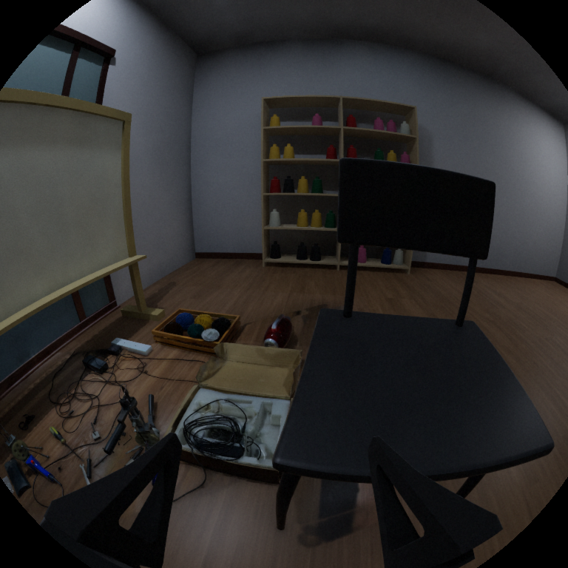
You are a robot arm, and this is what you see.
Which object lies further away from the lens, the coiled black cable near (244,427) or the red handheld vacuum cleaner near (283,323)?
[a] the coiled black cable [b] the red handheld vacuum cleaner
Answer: [b] the red handheld vacuum cleaner
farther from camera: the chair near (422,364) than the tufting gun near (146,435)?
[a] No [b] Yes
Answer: [a] No
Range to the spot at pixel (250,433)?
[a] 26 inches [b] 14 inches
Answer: [a] 26 inches
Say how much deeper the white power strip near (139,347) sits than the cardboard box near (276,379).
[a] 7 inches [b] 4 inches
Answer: [a] 7 inches
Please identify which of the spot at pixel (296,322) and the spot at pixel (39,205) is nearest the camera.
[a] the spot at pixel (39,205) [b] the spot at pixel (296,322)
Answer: [a] the spot at pixel (39,205)
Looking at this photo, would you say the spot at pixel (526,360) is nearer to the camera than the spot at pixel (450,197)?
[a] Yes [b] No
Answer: [b] No
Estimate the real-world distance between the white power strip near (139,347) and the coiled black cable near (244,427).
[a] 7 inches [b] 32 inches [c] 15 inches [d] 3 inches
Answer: [b] 32 inches
